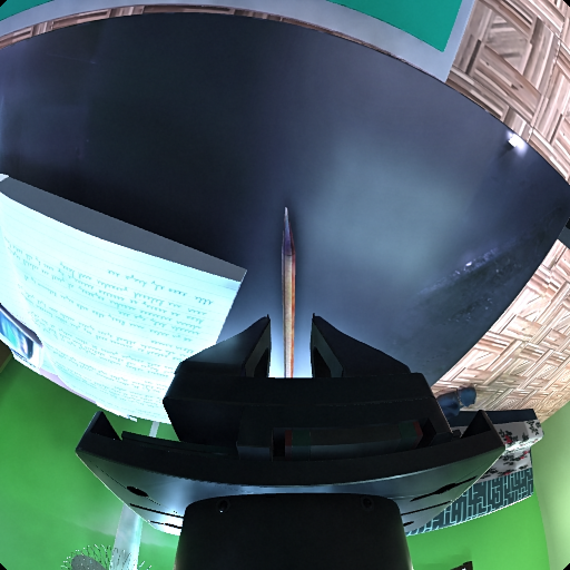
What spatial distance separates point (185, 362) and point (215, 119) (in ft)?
0.39

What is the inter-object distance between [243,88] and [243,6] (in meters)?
0.49

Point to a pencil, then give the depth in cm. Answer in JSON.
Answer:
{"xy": [291, 300], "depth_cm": 17.7}

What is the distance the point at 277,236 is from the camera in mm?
159

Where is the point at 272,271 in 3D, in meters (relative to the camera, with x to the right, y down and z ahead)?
(-0.008, -0.009, 0.174)

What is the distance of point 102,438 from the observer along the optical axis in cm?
4.4

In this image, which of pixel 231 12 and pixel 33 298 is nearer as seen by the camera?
pixel 33 298

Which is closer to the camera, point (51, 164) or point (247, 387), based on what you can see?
point (247, 387)

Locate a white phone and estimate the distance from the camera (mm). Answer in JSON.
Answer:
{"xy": [32, 342], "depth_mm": 186}

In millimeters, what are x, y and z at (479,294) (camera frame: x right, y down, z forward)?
(147, 7, 172)

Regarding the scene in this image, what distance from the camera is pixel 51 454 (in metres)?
0.75

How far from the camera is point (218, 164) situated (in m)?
0.14

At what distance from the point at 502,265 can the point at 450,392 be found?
110.1 cm

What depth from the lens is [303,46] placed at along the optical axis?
0.10 meters

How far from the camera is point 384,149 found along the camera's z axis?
4.87 inches

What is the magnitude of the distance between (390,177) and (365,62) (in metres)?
0.06

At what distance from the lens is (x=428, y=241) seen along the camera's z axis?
15.2cm

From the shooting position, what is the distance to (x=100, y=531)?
0.61 meters

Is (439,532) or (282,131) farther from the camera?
(439,532)
